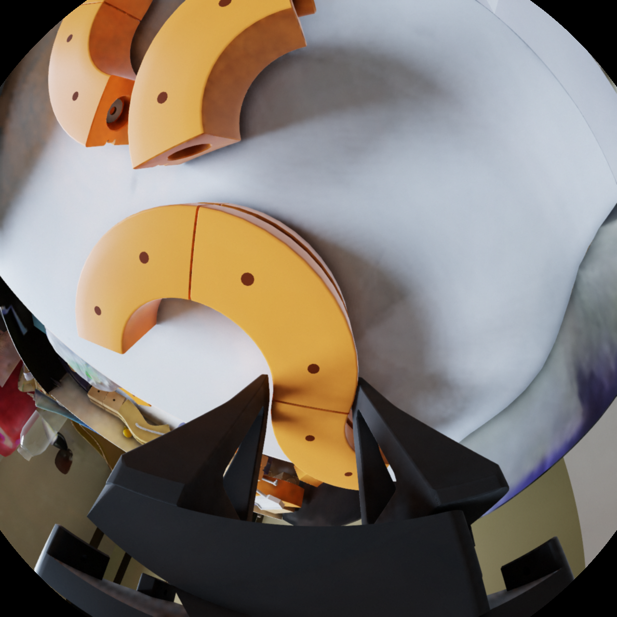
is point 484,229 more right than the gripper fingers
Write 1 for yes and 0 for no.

1

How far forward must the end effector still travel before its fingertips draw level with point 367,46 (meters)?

0.039m from the fingertips.

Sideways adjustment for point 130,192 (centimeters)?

Best guess: 9.4cm to the left.

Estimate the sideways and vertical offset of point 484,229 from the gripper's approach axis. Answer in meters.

Go 0.087m to the right and 0.071m up.

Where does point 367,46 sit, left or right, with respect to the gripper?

Going by the photo, right.

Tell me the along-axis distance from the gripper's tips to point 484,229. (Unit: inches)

1.1in in the pointing direction.

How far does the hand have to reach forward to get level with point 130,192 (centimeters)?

Point 130,192 is 2.8cm ahead.

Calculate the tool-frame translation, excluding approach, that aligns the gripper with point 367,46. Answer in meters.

It's 0.027m to the right and 0.165m up in the gripper's frame.

